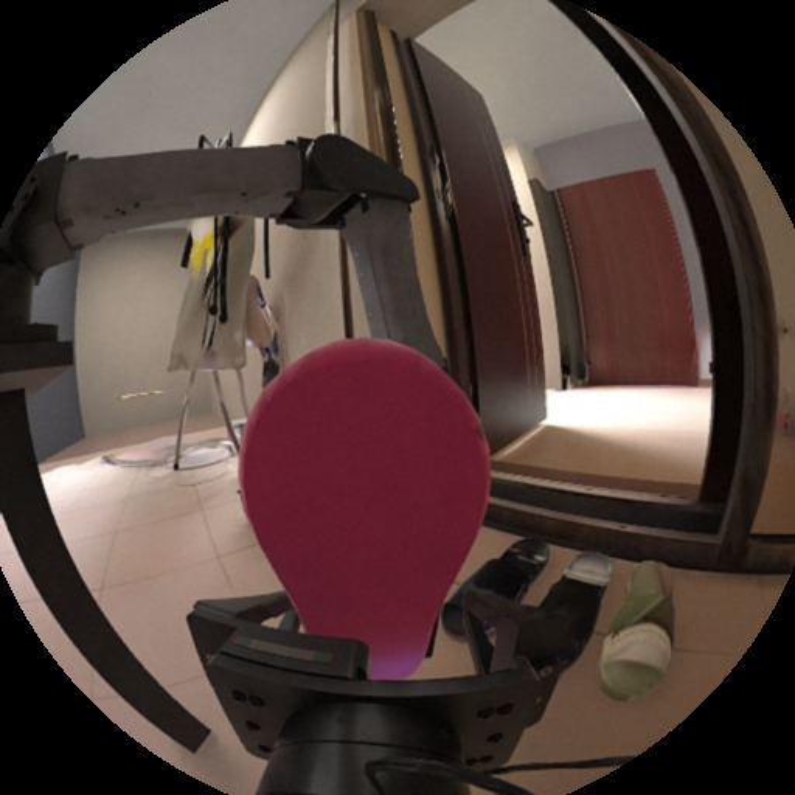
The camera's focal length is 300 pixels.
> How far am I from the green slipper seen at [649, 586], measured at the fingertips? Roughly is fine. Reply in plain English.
42 centimeters away.
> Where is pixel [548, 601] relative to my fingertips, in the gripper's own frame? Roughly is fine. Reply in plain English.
It's 20 centimeters right, 12 centimeters down and 15 centimeters forward.
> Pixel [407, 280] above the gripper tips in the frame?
Yes.
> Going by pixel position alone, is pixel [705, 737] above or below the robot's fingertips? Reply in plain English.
In the image, pixel [705, 737] is below the robot's fingertips.
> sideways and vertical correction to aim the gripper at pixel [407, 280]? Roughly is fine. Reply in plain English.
Approximately 2 centimeters right and 25 centimeters up.
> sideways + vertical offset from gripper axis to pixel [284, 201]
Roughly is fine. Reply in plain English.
Shift 9 centimeters left and 30 centimeters up.
